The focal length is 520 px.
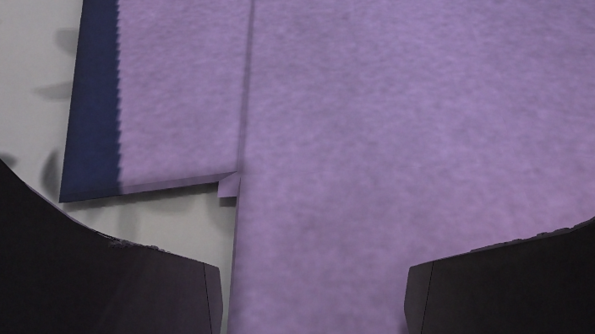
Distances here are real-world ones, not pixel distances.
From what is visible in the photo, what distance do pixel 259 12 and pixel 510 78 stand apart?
91 millimetres

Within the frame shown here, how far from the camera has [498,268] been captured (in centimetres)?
6.4

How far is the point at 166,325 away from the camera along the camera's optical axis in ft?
0.222

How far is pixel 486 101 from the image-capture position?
0.158 meters

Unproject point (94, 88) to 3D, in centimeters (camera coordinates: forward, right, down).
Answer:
(17.4, -6.7, -2.6)

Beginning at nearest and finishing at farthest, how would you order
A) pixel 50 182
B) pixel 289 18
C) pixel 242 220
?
pixel 242 220 < pixel 50 182 < pixel 289 18

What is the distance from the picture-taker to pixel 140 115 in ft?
0.540

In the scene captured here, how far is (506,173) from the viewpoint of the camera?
14.2 centimetres

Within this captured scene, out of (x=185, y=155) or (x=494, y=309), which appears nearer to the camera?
(x=494, y=309)

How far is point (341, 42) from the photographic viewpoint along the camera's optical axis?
17.9cm

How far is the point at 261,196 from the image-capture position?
0.468ft

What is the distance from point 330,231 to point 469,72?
0.073m

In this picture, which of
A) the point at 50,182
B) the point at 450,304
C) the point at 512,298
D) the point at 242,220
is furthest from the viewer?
the point at 50,182

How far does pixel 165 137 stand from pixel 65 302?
0.397 ft

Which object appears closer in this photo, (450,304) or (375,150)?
(450,304)

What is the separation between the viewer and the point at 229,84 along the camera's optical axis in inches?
6.71

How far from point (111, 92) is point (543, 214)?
13.4 cm

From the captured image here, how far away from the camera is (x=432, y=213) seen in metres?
0.136

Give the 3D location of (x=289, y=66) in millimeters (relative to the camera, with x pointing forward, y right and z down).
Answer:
(174, -3, -34)

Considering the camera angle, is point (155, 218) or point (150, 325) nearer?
point (150, 325)

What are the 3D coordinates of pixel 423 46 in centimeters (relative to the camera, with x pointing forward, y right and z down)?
(17.5, 4.2, -4.0)

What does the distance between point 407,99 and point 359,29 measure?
37 mm
